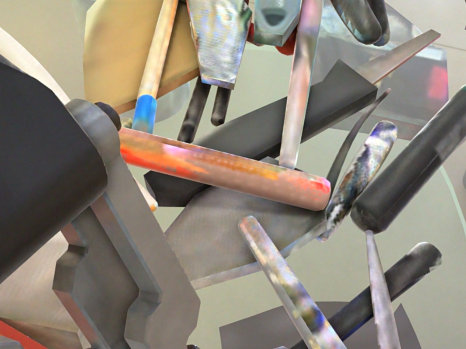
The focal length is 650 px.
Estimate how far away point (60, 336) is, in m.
0.175
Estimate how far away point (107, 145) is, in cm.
9.2
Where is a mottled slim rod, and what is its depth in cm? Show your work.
Pixel: (378, 151)
Opposite edges: (337, 154), (374, 176)
Size in pixels = √((374 - 337)² + (176 - 154)²) = 43 px
Physical size ≈ 1.6 cm
Depth = focal length · physical size / size in pixels = 650 · 1.6 / 43 = 24.2 cm
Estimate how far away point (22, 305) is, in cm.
17.7
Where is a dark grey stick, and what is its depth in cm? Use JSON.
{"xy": [422, 259], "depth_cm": 21.2}
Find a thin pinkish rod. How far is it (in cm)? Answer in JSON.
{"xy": [300, 100], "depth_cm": 24.4}
